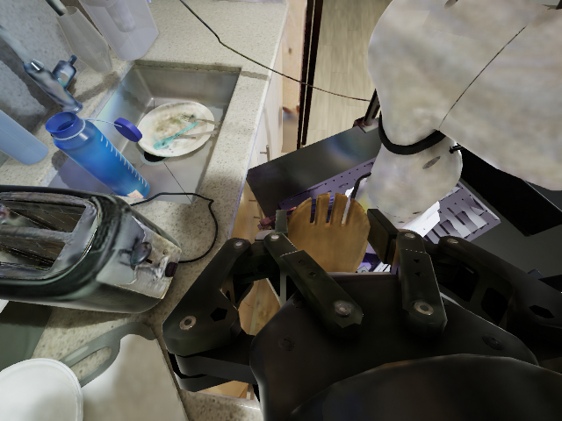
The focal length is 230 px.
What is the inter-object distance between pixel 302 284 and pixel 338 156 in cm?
63.3

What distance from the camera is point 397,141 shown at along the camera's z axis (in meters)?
0.280

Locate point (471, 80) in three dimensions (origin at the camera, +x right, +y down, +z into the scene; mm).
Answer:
(157, -108, 192)

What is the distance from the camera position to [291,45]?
3.590 ft

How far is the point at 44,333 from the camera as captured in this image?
0.408m

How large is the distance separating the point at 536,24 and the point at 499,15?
25 mm

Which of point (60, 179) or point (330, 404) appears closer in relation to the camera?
point (330, 404)

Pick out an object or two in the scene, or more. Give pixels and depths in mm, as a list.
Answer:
- translucent grey container (86, 35): 655 mm
- blue plastic water bottle (125, 177): 625 mm
- plate (152, 131): 836 mm
- toaster (104, 270): 278 mm
- pale blue bottle (18, 146): 533 mm

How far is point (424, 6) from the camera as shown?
205 millimetres

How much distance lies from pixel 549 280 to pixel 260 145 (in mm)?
813

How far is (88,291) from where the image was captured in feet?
0.892

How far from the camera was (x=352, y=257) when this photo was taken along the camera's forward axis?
0.176m

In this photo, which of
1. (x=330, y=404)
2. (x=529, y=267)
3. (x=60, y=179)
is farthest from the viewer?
(x=60, y=179)

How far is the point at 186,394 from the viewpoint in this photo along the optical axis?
0.369m

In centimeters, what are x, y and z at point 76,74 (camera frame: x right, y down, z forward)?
(-64.8, -43.1, 73.7)

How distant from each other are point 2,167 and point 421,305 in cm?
90.2

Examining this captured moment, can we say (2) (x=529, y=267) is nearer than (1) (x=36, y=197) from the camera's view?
No

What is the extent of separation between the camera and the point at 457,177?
304mm
